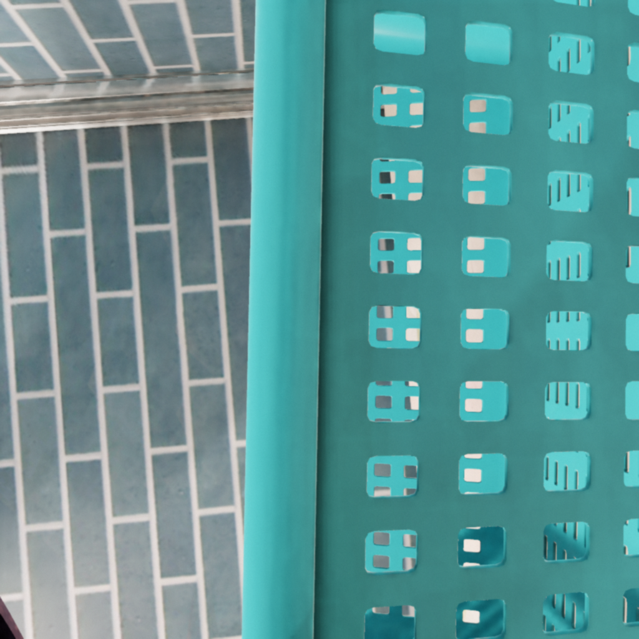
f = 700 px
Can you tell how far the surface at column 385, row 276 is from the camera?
Close to 10 cm.
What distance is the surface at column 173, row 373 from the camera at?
Its depth is about 67 cm.
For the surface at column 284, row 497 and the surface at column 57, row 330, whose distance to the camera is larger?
Farther: the surface at column 57, row 330
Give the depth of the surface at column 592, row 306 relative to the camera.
I'd estimate 11 cm.
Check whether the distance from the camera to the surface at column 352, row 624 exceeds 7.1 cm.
yes
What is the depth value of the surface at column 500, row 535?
I'd say 31 cm.
